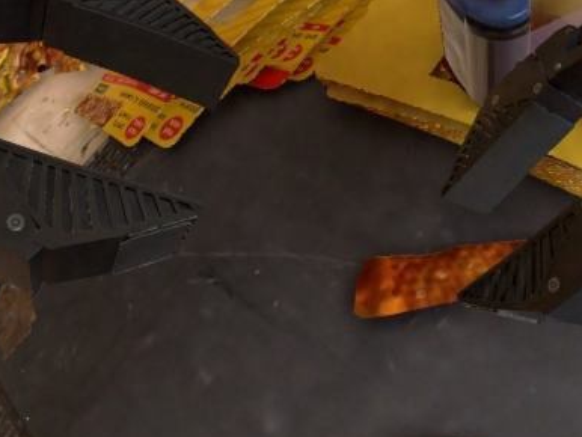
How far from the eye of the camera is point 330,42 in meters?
0.351

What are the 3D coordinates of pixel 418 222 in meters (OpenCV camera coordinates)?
(0.067, 0.002, 0.247)

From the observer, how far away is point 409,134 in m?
0.282

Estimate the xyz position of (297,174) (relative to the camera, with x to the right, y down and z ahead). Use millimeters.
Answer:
(4, -27, 293)

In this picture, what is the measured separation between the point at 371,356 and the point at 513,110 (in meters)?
0.128

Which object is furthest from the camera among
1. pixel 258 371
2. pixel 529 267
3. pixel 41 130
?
pixel 41 130

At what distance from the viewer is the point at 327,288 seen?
0.243m

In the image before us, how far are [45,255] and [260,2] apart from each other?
32.1 cm

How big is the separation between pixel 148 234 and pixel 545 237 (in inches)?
4.86

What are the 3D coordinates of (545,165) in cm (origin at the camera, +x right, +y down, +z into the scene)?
(13.2, -3.0, 22.4)

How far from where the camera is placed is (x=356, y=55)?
0.952 feet

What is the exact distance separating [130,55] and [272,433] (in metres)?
0.175

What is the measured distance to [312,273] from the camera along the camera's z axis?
0.824 ft

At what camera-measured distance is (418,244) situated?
240mm

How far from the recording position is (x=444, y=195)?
0.212 meters

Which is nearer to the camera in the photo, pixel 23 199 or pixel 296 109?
pixel 23 199

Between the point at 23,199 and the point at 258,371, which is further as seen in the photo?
the point at 258,371

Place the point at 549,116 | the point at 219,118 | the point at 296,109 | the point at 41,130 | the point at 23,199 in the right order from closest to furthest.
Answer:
the point at 23,199, the point at 549,116, the point at 296,109, the point at 219,118, the point at 41,130

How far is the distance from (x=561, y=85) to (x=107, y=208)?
164 mm

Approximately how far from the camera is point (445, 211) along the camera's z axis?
0.245 meters

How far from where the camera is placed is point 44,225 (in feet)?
0.357

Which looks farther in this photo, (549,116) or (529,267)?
(549,116)

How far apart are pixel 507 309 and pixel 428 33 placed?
20.2cm
